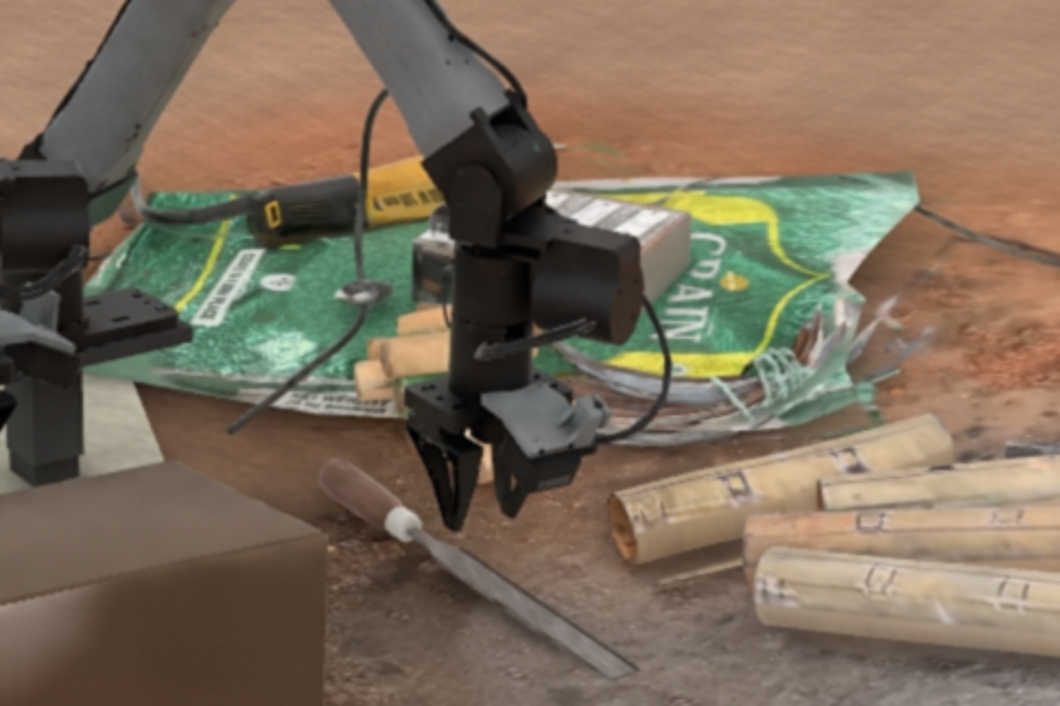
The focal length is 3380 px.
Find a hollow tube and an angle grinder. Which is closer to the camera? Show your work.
Hollow tube: pixel (1047, 619), depth: about 214.1 cm
Angle grinder: pixel (298, 202), depth: about 295.3 cm
Depths: 214.1 < 295.3
Closer: hollow tube
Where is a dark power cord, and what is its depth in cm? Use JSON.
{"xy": [213, 213], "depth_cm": 294.2}
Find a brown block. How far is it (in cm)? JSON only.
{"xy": [38, 656], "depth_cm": 201.7}
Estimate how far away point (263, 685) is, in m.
2.122
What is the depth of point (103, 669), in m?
2.047
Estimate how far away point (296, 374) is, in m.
2.654
